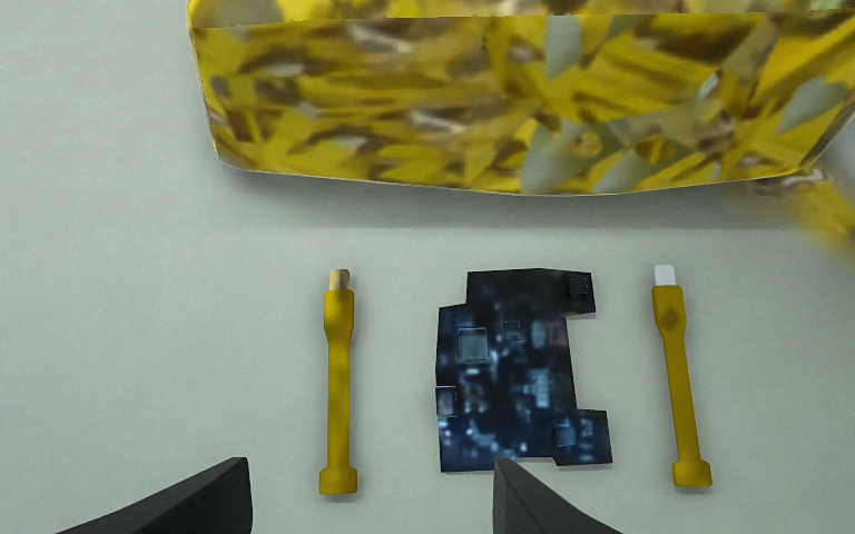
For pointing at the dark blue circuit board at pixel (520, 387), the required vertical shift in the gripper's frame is down.
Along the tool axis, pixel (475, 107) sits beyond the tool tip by 8 cm.
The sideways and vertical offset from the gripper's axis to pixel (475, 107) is 2 cm to the right and 6 cm up.
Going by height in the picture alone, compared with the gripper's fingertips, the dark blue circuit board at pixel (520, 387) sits higher.
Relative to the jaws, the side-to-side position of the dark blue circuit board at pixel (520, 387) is 4 cm to the right.
